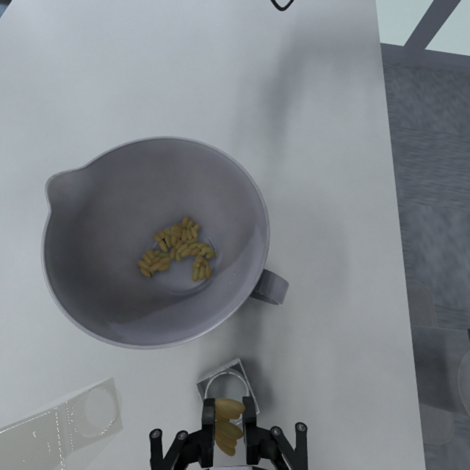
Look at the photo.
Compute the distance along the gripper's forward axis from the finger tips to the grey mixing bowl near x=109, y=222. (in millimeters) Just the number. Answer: 147
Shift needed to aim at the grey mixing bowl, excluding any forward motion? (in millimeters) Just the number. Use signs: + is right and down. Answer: -144, -129
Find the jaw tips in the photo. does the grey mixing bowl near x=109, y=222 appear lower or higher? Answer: higher
